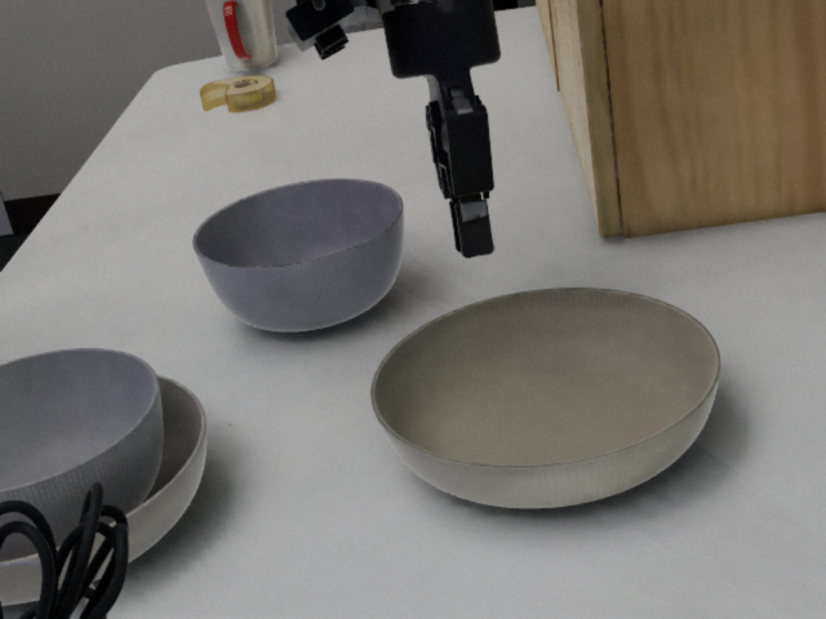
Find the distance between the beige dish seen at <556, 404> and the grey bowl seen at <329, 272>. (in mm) 206
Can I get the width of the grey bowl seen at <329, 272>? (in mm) 154
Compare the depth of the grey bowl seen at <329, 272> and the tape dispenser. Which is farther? tape dispenser
